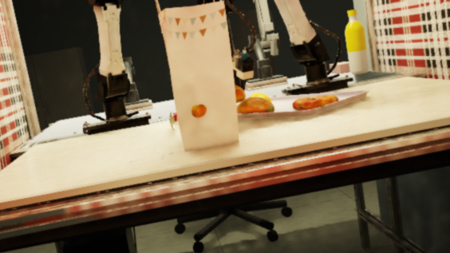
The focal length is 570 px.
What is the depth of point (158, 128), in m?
1.51
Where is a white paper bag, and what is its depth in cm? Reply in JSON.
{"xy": [197, 72], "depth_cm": 104.8}
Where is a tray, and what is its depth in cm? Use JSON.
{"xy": [282, 101], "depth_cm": 159.4}
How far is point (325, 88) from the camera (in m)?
1.69
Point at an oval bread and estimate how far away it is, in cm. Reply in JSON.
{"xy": [258, 106], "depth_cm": 134.8}
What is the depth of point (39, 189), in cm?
97.6
